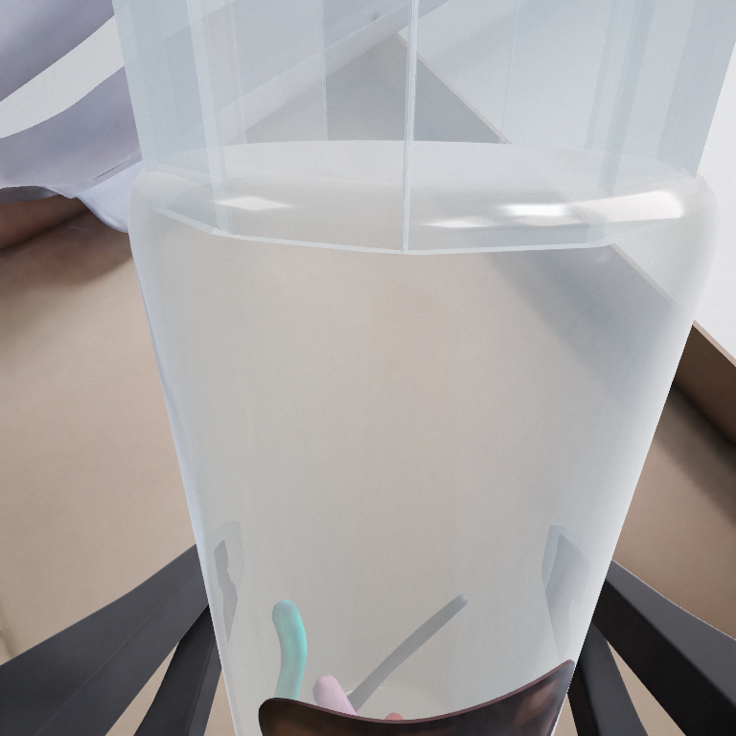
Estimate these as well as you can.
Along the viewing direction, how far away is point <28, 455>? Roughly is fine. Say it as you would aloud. Seventeen inches
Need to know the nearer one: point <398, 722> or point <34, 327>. Point <398, 722>
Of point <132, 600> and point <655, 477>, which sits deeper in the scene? Point <655, 477>
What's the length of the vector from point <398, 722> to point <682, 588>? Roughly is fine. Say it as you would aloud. Eighteen inches
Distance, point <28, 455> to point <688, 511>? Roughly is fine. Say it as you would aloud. Twenty-three inches
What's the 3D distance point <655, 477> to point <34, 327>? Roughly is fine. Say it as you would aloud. Twenty-four inches
